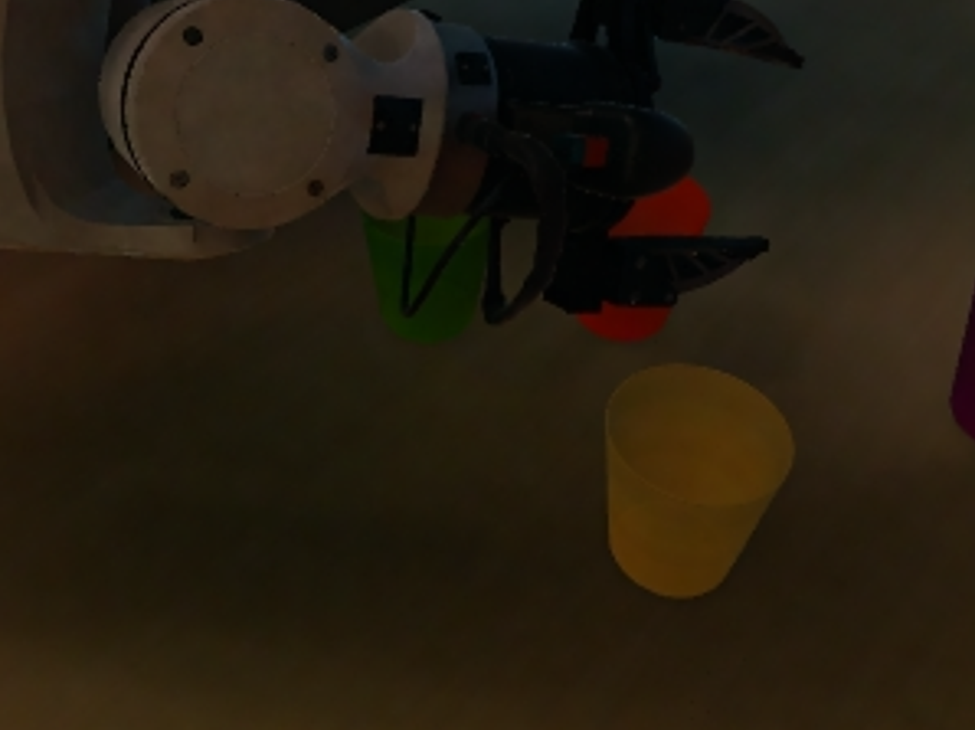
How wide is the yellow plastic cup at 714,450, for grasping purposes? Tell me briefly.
The true width of the yellow plastic cup at 714,450 is 7.3 cm.
